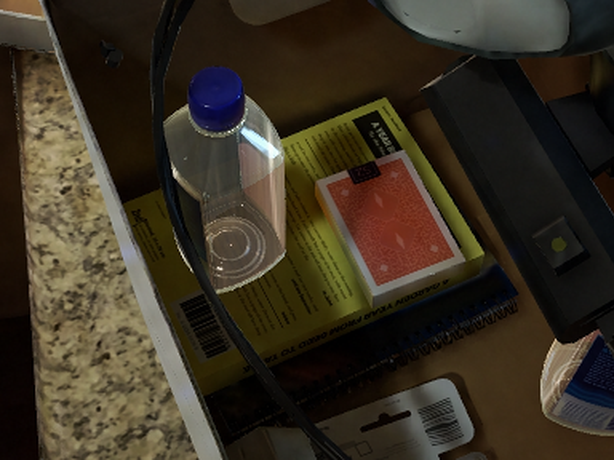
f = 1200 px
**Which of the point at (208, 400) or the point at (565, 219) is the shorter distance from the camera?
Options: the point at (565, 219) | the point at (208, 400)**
the point at (565, 219)

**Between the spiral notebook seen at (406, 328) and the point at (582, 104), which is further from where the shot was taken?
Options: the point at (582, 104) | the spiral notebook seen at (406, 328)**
the spiral notebook seen at (406, 328)

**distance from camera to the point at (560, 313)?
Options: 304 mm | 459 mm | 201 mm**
459 mm

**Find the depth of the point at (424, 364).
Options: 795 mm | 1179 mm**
795 mm

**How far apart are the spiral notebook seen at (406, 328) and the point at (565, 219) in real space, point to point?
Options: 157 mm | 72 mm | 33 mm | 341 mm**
341 mm

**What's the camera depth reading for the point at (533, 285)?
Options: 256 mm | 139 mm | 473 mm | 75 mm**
473 mm

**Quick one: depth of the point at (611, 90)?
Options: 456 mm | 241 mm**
456 mm

